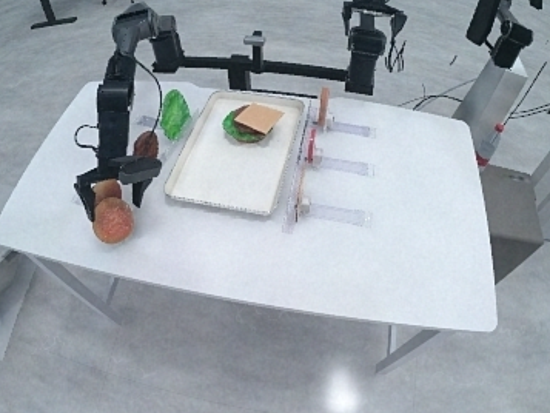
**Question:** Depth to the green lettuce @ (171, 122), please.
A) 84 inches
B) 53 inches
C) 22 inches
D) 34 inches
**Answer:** D)

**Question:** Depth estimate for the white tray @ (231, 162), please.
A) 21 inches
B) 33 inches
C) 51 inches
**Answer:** B)

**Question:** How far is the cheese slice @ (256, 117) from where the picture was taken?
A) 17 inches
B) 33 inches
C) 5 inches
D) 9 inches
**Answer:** B)

